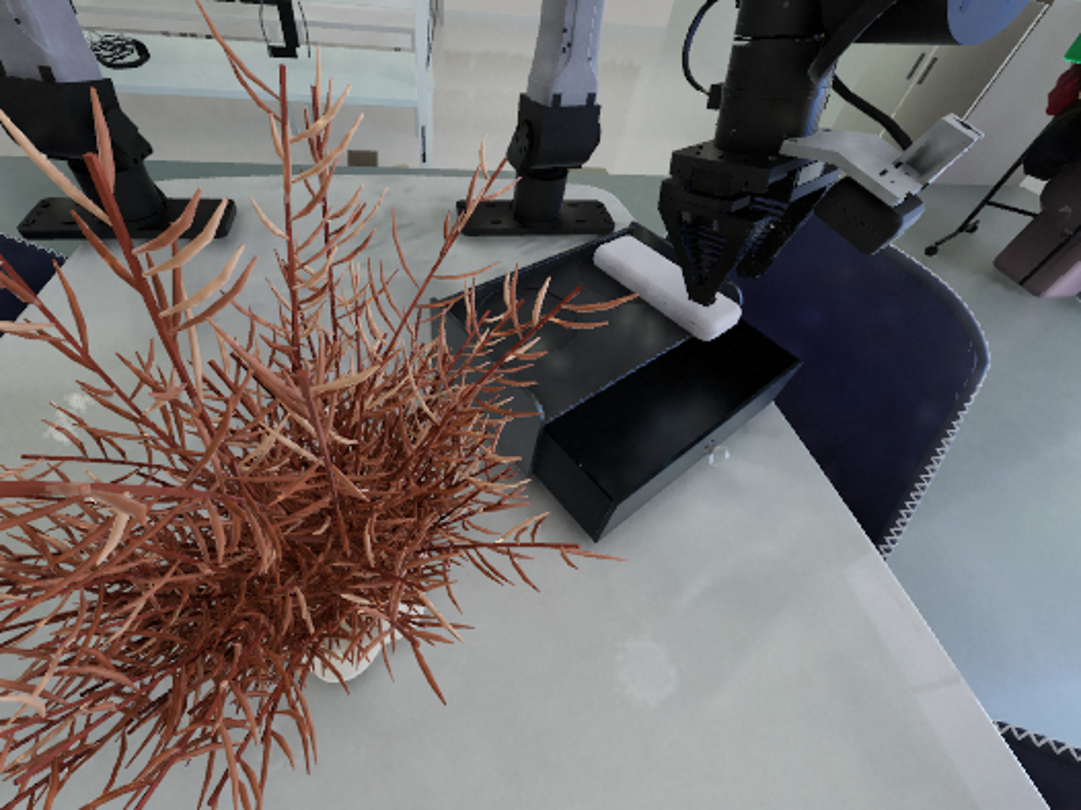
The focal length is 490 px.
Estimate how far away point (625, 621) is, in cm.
31.6
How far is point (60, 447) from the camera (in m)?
0.360
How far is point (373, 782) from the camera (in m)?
0.251
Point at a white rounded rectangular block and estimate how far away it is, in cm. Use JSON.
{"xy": [660, 284], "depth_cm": 41.5}
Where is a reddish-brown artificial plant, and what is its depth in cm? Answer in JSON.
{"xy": [331, 517], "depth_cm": 18.7}
